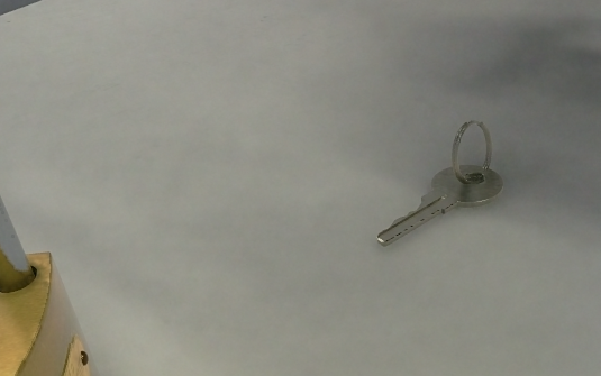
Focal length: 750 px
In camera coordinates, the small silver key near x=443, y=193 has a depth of 205 millimeters.
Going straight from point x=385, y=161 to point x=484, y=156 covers 29 millimeters.
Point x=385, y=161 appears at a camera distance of 229 millimeters.
